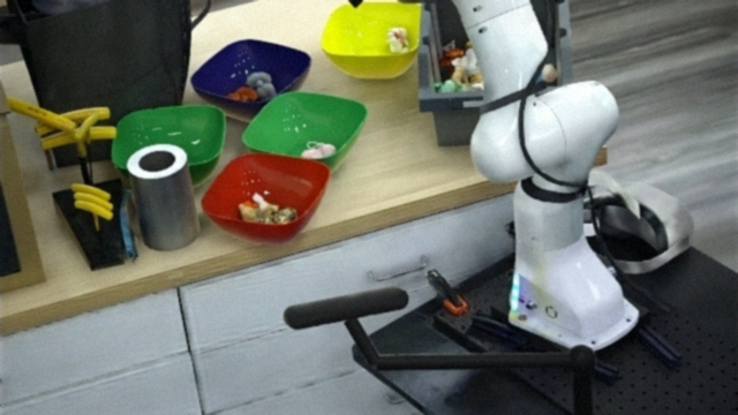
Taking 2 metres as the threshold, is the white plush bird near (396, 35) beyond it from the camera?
yes
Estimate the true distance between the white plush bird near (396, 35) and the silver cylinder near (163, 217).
0.71 metres
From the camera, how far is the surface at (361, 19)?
3.89 metres
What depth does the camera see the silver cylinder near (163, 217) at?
3.38 metres
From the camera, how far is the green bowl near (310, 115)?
3.64 metres
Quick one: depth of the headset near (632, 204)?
3.42 metres
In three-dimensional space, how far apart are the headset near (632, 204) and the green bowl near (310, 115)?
0.63 metres
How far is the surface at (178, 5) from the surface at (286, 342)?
0.65 metres
